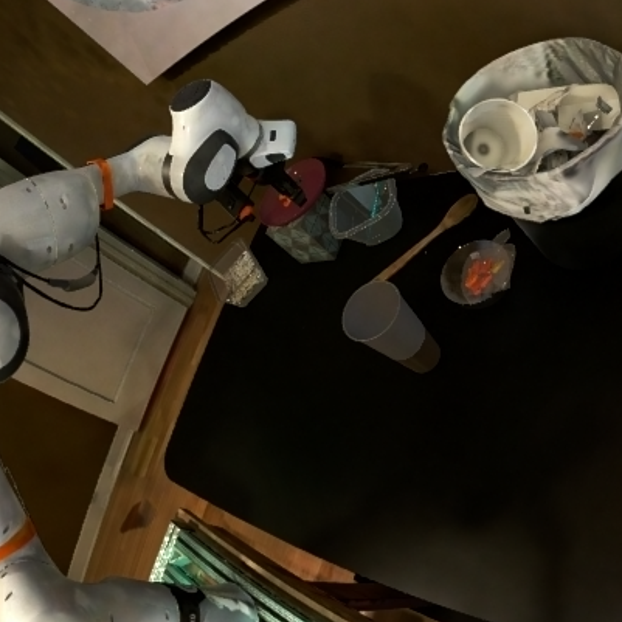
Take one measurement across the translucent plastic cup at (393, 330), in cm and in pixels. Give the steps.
Real size ≈ 8.4 cm
Endpoints: (382, 353), (407, 304)
Apparent size = √((407 - 382)² + (353 - 304)²) = 55 px
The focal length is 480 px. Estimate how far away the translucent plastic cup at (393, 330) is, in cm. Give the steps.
Depth = focal length · real size / apparent size = 480 · 8.4 / 55 = 73.3 cm
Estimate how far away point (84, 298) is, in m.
2.325
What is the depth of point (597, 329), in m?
0.635
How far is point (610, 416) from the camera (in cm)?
56.6
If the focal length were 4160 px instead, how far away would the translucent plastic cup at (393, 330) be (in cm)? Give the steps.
Depth = focal length · real size / apparent size = 4160 · 8.4 / 55 = 635.3 cm
